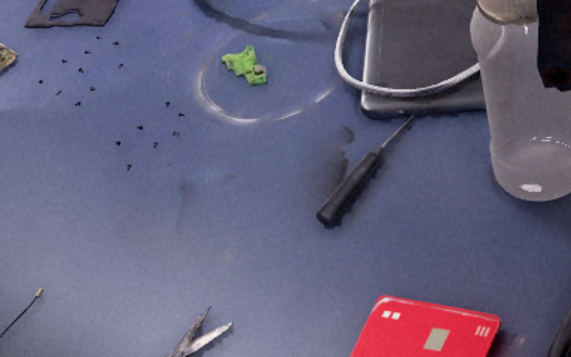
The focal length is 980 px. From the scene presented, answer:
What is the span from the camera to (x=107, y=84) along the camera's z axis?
588 millimetres

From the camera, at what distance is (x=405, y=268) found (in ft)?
1.45

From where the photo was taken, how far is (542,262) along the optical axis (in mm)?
426

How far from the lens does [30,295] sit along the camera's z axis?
0.48 meters

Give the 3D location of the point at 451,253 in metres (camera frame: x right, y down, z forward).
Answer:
(0.074, 0.033, 0.441)

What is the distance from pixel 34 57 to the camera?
0.63 metres

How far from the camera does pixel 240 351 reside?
432 mm

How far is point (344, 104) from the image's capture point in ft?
1.72

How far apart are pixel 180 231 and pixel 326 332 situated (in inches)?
4.02

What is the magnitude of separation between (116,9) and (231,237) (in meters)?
0.23

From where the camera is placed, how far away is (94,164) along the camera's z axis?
54.1 cm

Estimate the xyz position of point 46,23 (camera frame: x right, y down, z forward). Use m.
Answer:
(-0.158, -0.103, 0.645)

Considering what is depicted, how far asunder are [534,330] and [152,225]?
0.20 metres

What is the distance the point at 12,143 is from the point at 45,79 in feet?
0.18

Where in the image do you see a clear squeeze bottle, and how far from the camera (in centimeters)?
(550, 121), 41.1 centimeters
